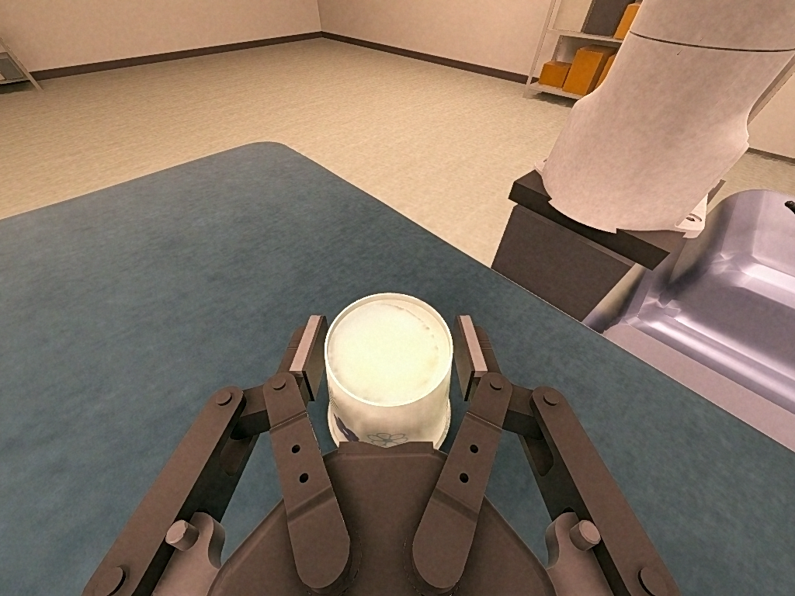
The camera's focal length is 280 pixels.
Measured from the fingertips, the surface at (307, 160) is 0.368 metres away.
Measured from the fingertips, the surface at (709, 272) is 0.330 metres away.
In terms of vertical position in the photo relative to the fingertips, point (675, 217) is further up.
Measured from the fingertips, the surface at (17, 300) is 0.341 metres away.
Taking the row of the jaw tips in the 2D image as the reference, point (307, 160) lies above it.
